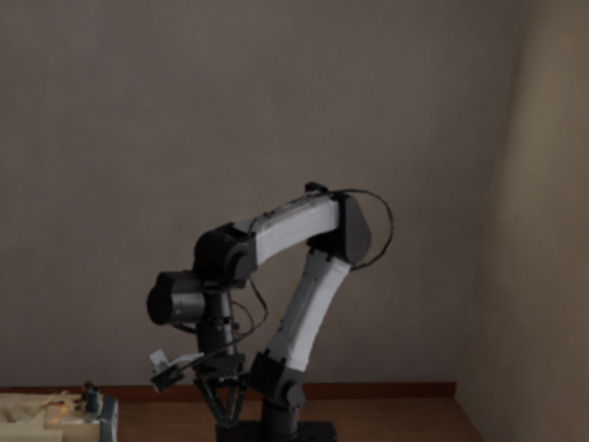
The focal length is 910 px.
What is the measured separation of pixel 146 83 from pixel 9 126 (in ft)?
1.467

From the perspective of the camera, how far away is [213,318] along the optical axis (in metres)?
1.330

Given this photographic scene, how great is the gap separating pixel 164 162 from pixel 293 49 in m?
0.570

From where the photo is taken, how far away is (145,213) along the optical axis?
3.154m

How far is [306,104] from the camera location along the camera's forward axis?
3.129 metres

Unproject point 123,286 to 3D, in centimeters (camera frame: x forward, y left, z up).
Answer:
(322.6, 59.2, -22.9)

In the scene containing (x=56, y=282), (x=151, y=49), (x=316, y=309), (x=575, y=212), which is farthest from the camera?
(x=56, y=282)

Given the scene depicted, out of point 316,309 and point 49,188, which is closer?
point 316,309

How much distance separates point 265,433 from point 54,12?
1821mm

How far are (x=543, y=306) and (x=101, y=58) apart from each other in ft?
5.296

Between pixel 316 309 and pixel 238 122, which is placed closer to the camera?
pixel 316 309

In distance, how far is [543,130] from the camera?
9.698 feet

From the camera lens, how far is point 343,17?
305.6 cm

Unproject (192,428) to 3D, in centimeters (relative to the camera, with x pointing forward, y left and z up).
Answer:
(322.6, 35.9, -73.4)

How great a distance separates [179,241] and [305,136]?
22.32 inches

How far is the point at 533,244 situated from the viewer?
9.809 ft

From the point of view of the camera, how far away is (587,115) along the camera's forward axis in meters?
2.682

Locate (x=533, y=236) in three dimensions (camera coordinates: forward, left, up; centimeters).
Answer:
(299.3, -79.5, -5.0)

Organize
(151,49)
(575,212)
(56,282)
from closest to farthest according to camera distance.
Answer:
(575,212) → (151,49) → (56,282)

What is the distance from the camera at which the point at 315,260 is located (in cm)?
150.0

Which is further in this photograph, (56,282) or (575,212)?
(56,282)

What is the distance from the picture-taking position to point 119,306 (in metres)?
3.248

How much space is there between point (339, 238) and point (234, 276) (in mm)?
240
